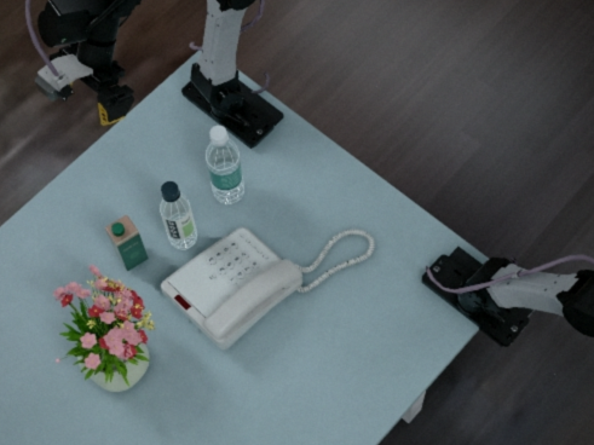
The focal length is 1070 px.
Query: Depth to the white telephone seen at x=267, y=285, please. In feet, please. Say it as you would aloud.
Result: six feet
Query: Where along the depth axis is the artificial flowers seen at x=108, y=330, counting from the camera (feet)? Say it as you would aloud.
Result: six feet
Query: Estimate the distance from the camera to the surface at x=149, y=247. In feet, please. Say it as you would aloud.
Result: seven feet
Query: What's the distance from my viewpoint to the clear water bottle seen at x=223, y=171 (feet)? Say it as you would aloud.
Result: six feet
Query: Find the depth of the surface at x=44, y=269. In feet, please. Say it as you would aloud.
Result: seven feet
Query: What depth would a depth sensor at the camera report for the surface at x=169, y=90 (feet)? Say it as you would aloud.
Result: seven feet
